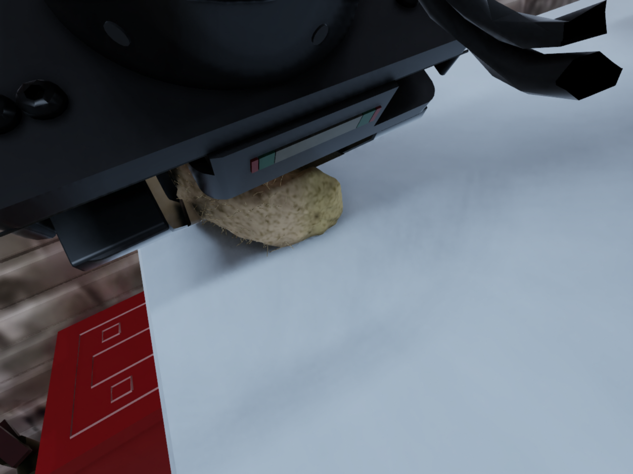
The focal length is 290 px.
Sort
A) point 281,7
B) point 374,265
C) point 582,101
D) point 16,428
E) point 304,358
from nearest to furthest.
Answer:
point 281,7 < point 304,358 < point 374,265 < point 582,101 < point 16,428

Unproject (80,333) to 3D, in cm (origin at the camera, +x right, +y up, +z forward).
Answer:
(-29.6, -12.2, 37.0)

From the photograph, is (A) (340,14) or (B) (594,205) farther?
(B) (594,205)

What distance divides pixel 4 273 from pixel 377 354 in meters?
0.467

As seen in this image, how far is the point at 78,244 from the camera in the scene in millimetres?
62

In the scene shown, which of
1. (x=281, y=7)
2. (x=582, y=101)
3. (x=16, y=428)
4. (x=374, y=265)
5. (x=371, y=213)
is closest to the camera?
(x=281, y=7)

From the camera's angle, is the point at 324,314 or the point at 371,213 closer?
the point at 324,314

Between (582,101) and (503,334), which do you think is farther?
(582,101)

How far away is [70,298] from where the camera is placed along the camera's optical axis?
1.309ft

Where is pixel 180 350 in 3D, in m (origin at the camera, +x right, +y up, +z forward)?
(-0.044, -0.037, 0.095)

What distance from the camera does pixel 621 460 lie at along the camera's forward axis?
6.0cm

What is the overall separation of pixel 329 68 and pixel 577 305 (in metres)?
0.094

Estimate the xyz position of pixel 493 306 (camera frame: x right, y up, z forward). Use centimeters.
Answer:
(5.4, -2.1, 8.9)

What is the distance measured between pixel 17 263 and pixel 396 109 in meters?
0.468

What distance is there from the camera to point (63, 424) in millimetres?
288

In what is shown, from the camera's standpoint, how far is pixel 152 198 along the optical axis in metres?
0.068

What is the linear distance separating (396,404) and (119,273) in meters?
0.451

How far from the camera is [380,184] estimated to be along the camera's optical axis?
146 millimetres

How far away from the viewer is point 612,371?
0.234ft

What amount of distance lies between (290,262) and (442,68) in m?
0.079

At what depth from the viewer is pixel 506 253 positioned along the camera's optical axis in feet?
0.337

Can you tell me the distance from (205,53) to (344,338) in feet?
0.254

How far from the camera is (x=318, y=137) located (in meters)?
0.064
